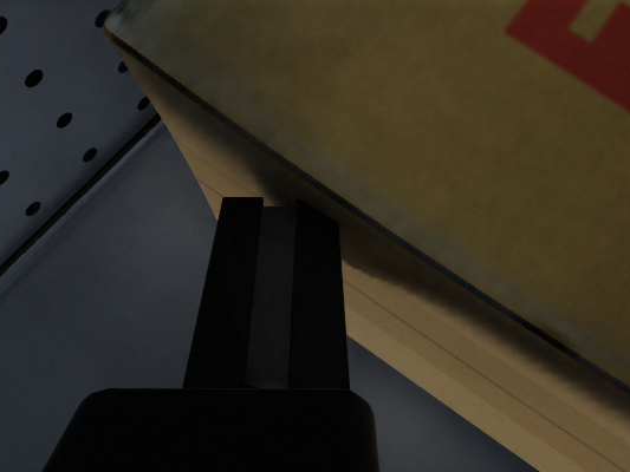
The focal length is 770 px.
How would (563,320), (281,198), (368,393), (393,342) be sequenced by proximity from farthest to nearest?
1. (368,393)
2. (393,342)
3. (281,198)
4. (563,320)

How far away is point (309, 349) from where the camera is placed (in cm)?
10.4

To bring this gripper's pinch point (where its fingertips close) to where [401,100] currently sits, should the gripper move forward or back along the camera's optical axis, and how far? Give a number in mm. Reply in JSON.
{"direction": "back", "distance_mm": 25}

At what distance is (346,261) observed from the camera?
0.15m

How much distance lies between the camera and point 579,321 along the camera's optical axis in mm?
102

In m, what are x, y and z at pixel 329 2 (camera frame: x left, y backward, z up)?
(-0.002, -0.115, 0.035)

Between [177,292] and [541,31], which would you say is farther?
[177,292]

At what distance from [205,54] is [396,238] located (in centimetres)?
3.9

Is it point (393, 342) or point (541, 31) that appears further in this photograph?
point (393, 342)

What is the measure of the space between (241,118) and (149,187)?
0.501ft

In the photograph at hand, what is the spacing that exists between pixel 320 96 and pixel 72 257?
0.16 metres

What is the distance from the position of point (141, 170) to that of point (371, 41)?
159 millimetres

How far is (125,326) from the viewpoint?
242 mm

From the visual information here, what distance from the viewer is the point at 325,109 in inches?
4.35

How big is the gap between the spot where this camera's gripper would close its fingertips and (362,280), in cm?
2.5

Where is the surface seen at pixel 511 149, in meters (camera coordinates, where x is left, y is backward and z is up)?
(-0.028, -0.109, 0.012)

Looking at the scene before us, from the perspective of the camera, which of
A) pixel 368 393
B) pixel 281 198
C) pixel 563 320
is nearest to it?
pixel 563 320

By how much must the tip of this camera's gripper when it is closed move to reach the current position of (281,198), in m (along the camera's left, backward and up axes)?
(0.000, -0.001, 0.011)

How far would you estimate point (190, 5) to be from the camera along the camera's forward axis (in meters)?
0.11

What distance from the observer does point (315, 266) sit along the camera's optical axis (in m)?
0.12

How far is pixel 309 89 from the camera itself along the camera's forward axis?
11.1cm

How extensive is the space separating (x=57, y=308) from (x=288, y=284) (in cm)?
15.2

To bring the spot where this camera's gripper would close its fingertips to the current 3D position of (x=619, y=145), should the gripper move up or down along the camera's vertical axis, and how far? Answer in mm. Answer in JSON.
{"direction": "up", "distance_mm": 17}

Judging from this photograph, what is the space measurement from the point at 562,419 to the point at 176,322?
0.13 m

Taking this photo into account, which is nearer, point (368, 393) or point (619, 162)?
point (619, 162)

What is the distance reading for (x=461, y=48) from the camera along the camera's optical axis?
0.372 ft

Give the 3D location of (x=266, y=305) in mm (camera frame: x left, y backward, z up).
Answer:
(7, -111, -10)
